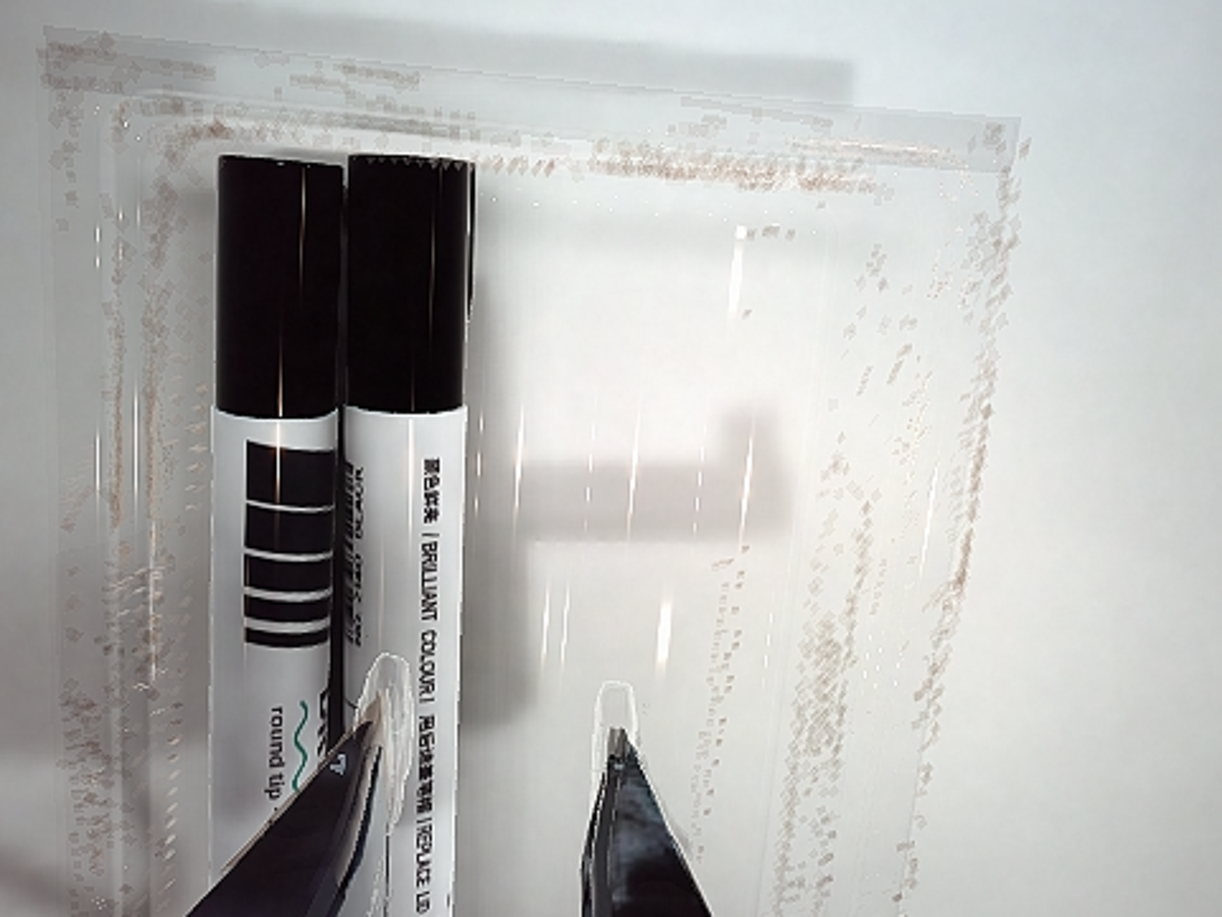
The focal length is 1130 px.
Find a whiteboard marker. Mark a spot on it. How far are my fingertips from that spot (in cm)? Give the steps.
Where the fingertips would meet: at (508, 708), depth ≈ 11.7 cm
Whiteboard marker: at (278, 659), depth ≈ 14.6 cm
Ahead = object depth - fingertip depth = 14.6 - 11.7 = 2.9 cm
Right of the fingertips ≈ -3.2 cm
Down from the fingertips ≈ 0.0 cm
Distance = √(ahead² + right² + down²) = √(2.9² + (-3.2)² + 0.0²) = 4.3 cm
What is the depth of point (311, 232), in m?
0.136
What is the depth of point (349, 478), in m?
0.144
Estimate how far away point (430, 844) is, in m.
0.154
